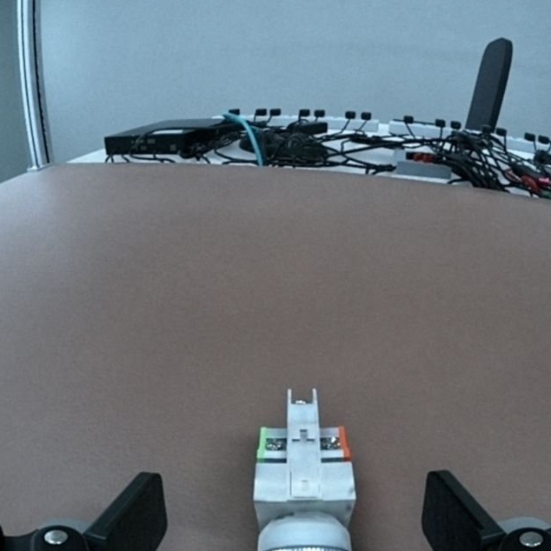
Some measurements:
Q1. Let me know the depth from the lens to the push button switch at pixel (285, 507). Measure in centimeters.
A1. 9.7

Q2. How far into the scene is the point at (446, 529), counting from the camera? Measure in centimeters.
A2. 7.2

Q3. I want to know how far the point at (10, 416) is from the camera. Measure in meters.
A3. 0.159

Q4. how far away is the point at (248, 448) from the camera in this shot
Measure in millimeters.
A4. 154

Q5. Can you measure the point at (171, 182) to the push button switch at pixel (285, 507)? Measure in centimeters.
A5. 50.0

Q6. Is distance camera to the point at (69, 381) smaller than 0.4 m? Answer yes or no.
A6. yes

